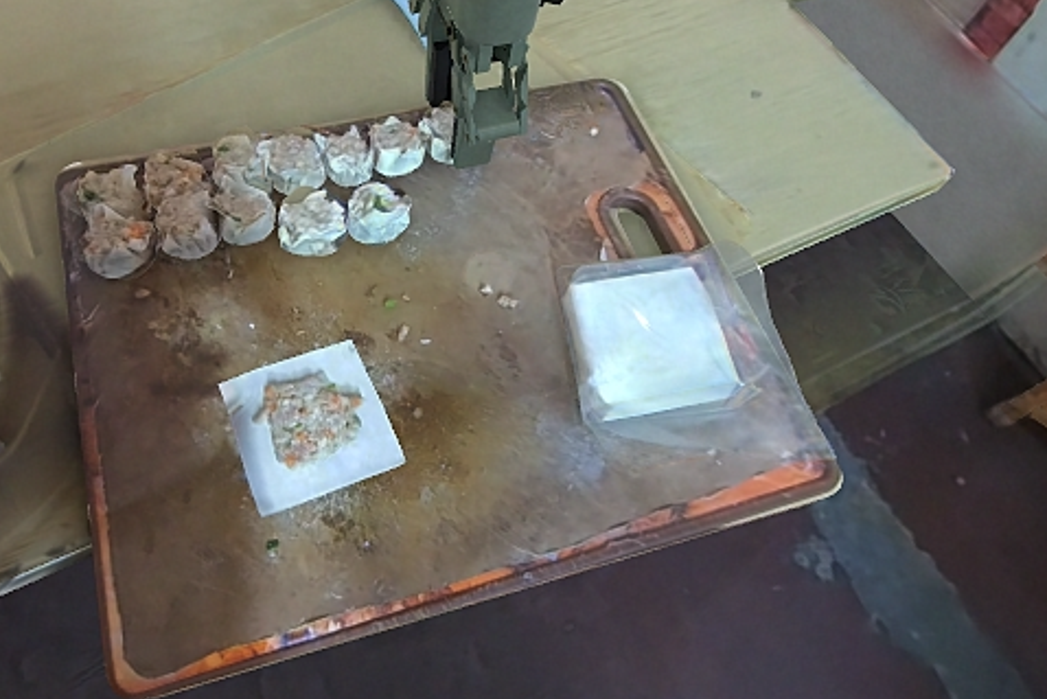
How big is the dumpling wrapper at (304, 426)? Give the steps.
True span ≈ 7.5 cm
Edges: (240, 451), (378, 398)
Span in the image = √((378 − 240)² + (451 − 398)²) = 148 px
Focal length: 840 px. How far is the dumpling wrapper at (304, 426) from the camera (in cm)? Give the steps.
Distance = focal length × true span ÷ span in the image = 840 × 7.5 ÷ 148 = 42.6 cm
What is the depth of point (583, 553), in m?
0.407
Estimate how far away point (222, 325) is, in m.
0.455
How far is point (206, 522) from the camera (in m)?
0.399
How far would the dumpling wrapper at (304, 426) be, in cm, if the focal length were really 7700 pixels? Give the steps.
Distance = focal length × true span ÷ span in the image = 7700 × 7.5 ÷ 148 = 390.2 cm
